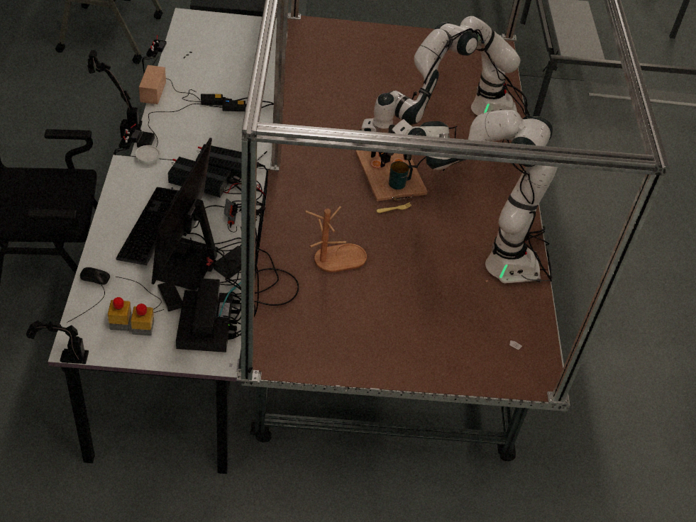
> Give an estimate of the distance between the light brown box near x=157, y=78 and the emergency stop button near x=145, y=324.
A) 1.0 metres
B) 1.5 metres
B
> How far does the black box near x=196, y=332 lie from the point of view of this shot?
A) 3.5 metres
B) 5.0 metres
A
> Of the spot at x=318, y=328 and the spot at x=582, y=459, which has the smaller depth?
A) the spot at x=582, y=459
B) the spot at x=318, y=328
B
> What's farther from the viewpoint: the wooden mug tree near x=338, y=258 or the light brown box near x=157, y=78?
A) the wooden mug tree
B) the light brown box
B
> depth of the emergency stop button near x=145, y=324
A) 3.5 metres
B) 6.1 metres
A
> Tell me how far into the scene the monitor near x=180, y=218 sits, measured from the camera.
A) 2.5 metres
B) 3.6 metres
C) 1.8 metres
B
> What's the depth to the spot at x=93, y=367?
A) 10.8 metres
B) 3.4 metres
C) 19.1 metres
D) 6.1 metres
B
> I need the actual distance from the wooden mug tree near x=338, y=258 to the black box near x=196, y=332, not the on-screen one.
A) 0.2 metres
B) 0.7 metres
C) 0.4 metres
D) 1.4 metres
B
